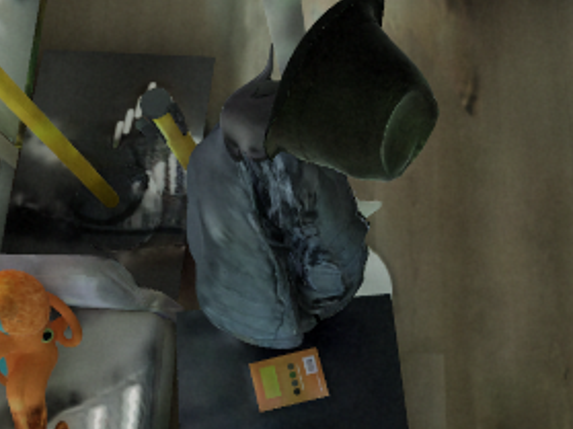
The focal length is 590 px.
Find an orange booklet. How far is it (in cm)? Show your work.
Location: (294, 382)
Edge pixels: (255, 388), (322, 371)
Apparent size = √((322 - 255)² + (388 - 371)²) = 69 px
True size ≈ 18.8 cm
Distance from the camera = focal length × true size / apparent size = 590 × 18.8 / 69 = 160.8 cm
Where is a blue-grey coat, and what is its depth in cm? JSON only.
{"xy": [253, 292], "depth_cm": 97.6}
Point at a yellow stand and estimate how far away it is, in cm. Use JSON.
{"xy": [159, 115], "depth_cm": 129.4}
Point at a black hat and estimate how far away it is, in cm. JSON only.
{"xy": [362, 103], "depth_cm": 58.6}
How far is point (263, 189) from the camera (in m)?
0.79
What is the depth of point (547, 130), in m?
2.06
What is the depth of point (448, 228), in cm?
203.4
